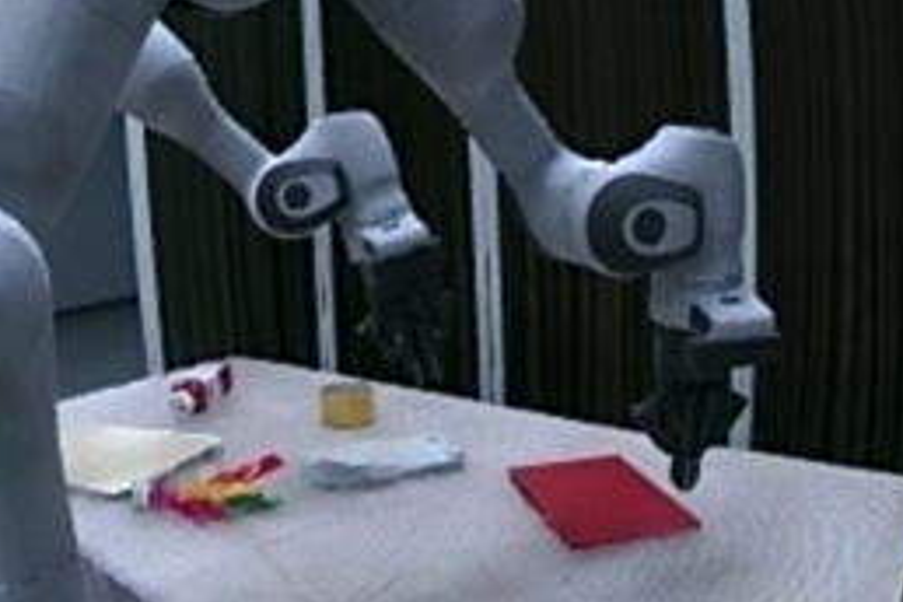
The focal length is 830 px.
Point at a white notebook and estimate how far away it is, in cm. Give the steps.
Position in the image: (379, 460)
Opposite edges: (304, 469), (454, 447)
Apparent size = √((454 - 304)² + (469 - 447)²) = 152 px
Real size ≈ 20.5 cm
Distance from the camera = focal length × real size / apparent size = 830 × 20.5 / 152 = 111.9 cm
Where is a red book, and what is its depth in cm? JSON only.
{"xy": [624, 505], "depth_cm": 88.7}
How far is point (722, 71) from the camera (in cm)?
131.7
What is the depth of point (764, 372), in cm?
130.0
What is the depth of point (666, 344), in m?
0.734
